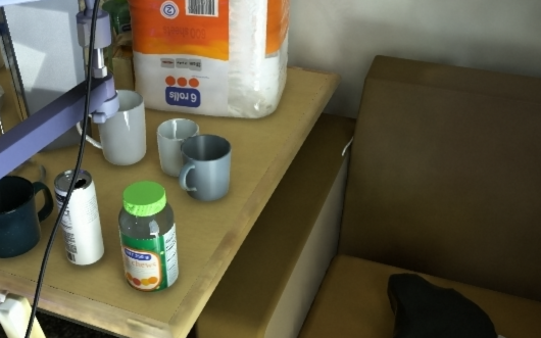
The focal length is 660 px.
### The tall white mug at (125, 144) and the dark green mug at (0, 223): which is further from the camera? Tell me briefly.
It would be the tall white mug.

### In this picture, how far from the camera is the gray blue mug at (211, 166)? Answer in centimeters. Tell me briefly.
Somewhere near 111.7 cm.

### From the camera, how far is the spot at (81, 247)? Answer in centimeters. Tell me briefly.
Depth: 98.4 cm.

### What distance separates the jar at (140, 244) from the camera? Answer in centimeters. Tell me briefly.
I'd say 91.5 cm.

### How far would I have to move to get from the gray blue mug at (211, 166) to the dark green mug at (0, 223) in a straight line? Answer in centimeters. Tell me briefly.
About 34.8 cm, straight-line.

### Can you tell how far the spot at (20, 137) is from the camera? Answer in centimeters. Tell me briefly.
Looks like 50.2 cm.

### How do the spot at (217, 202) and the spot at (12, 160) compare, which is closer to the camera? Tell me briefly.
Closer: the spot at (12, 160)

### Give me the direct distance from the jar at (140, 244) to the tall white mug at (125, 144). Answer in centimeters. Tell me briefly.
My estimate is 34.4 cm.

